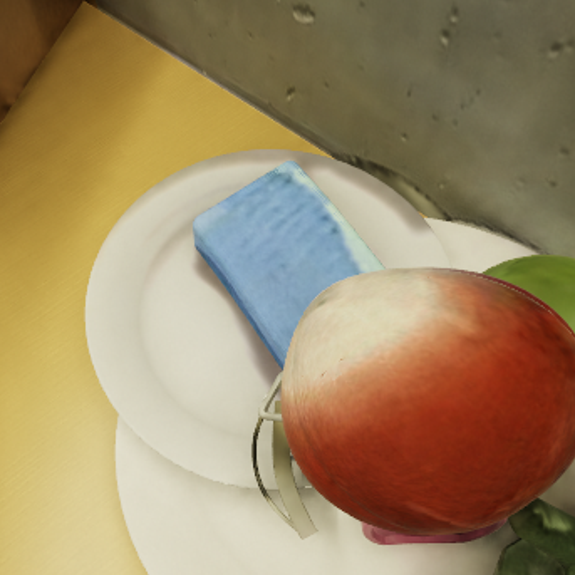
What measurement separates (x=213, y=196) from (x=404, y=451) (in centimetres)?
19.5

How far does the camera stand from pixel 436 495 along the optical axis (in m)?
0.126

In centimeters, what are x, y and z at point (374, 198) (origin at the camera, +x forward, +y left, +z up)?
(28.5, -4.0, 4.1)

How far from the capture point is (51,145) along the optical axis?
388 mm

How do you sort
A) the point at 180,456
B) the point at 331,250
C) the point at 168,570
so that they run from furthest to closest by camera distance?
the point at 331,250 > the point at 180,456 > the point at 168,570

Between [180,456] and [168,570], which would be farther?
[180,456]

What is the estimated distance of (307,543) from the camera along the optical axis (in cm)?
20.9

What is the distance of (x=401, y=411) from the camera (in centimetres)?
12.6

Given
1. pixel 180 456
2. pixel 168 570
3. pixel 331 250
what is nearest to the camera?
pixel 168 570

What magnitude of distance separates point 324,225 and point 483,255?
0.258 feet

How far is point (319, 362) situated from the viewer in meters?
0.142

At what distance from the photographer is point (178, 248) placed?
0.281 m

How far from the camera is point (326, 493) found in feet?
0.487

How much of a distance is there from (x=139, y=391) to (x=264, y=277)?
7.6cm

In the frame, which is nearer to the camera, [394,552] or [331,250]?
[394,552]

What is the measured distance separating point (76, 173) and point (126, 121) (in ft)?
0.184

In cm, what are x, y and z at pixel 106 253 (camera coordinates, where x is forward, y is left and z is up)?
(26.1, 8.9, 1.6)

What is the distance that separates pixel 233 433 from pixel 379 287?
11.6 centimetres

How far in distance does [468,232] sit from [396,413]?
179mm

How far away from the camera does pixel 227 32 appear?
1.232 feet

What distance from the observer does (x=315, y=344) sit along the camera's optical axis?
0.147 meters

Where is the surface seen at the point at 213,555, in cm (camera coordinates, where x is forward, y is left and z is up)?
(20.2, 2.9, -10.9)
